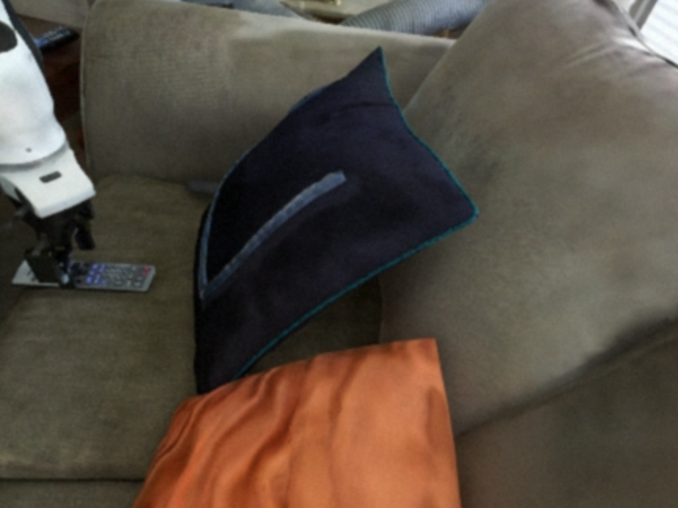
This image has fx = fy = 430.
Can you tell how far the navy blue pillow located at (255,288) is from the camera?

49.1 centimetres.

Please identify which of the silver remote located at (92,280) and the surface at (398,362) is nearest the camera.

The surface at (398,362).

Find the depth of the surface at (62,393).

55.2 centimetres.

